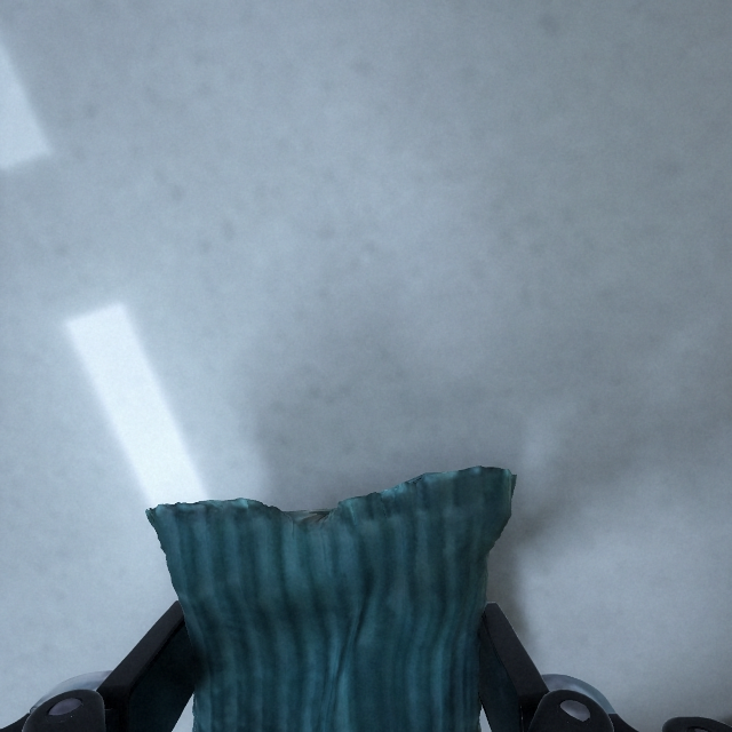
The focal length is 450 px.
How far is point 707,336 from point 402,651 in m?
0.125

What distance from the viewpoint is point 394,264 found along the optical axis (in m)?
0.132

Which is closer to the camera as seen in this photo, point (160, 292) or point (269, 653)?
point (269, 653)

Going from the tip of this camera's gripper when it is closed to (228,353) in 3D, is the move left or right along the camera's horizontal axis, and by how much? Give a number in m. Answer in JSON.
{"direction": "left", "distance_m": 0.035}

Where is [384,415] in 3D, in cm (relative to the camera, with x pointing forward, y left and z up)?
(14.1, -0.6, -1.6)

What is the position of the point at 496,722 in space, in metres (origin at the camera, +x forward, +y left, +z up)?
(0.101, -0.030, -0.080)

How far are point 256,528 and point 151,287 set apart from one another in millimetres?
80

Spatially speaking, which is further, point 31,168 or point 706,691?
point 706,691

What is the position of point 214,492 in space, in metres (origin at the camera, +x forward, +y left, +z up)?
(0.148, 0.050, -0.042)

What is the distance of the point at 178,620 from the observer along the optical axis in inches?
4.28

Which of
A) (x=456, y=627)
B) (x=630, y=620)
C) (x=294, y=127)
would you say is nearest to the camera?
(x=456, y=627)

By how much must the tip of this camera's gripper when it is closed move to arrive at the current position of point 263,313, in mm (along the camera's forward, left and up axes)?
(4, 23, 90)

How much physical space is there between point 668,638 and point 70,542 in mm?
211

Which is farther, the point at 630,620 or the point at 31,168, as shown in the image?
the point at 630,620

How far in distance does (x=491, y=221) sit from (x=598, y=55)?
50mm

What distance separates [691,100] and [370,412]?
12.5 cm

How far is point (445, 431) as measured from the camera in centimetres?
14.2

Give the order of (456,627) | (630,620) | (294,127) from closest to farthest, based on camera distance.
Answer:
(456,627)
(294,127)
(630,620)

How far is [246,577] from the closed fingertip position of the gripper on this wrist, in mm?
49

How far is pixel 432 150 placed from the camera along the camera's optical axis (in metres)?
0.125

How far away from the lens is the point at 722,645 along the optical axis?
158 millimetres

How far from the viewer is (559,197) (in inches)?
5.01

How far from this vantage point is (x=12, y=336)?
0.450ft

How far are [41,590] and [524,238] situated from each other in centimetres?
19.9

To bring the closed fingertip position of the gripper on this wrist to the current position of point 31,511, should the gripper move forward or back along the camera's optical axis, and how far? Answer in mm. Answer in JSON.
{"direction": "forward", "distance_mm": 18}

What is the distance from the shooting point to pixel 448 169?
126 mm

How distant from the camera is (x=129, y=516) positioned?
0.491 ft
